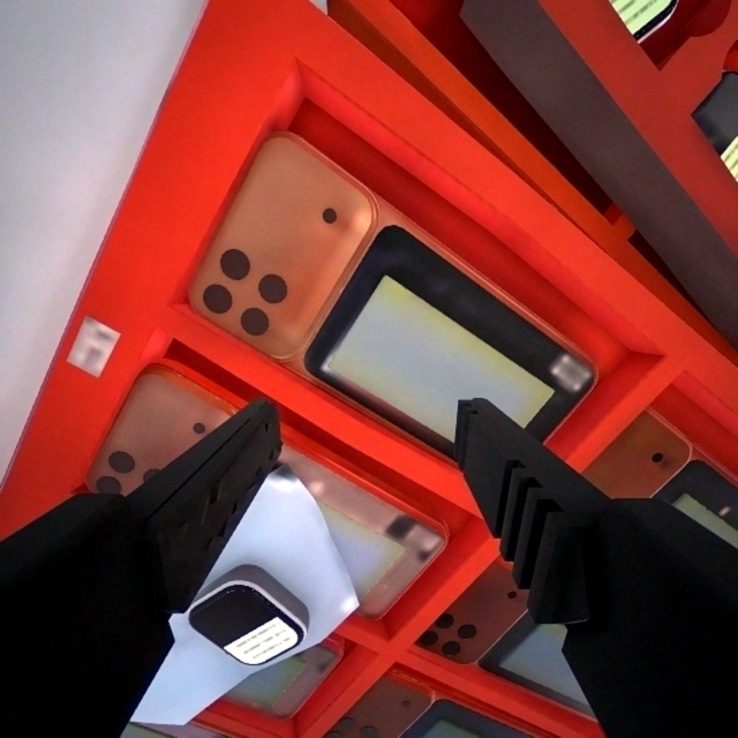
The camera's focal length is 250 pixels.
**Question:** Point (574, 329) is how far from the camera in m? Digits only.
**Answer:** 0.116

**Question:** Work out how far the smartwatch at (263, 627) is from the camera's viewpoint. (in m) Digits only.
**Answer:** 0.117

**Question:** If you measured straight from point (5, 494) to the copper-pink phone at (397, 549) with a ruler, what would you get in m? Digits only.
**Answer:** 0.180

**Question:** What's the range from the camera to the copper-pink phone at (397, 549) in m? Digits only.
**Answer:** 0.130

